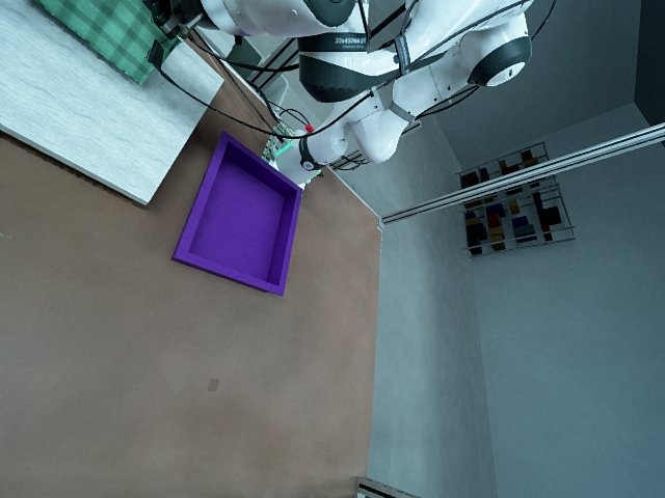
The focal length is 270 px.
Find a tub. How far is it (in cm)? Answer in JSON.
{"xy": [251, 208], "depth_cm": 83.7}
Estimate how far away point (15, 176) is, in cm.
47.0
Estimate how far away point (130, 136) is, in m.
0.549
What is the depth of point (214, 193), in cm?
75.0
